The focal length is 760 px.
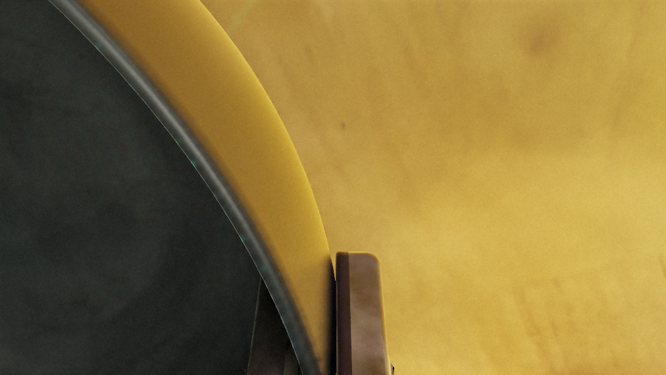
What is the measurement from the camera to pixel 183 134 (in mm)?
73

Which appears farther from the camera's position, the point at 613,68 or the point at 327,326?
the point at 613,68

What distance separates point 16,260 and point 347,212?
0.264ft

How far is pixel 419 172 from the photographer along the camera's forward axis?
0.190 m

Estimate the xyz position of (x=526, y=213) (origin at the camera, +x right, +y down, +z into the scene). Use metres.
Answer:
(0.049, 0.006, 0.191)

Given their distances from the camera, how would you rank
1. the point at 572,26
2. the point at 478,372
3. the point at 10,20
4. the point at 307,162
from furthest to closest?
the point at 478,372 → the point at 307,162 → the point at 572,26 → the point at 10,20

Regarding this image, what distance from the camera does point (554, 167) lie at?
18.4 cm

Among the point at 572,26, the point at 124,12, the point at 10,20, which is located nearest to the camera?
the point at 124,12

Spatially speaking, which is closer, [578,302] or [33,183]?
[33,183]

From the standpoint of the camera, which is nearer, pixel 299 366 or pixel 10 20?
pixel 299 366

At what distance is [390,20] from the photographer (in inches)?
6.78

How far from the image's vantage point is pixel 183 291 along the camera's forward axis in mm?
164

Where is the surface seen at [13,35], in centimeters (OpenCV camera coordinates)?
(-6.0, -2.9, 14.4)

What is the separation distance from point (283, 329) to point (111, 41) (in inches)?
1.68

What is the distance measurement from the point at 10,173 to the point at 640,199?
0.144m

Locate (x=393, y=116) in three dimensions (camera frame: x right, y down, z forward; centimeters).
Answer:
(1.5, -1.7, 18.4)

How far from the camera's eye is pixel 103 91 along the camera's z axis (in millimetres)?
145

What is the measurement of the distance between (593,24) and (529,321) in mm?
83

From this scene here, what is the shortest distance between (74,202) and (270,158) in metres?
0.083

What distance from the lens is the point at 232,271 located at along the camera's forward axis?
0.154m

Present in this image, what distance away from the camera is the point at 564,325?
0.676 ft

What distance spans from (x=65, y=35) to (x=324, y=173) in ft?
0.246

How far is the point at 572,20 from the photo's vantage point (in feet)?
0.546
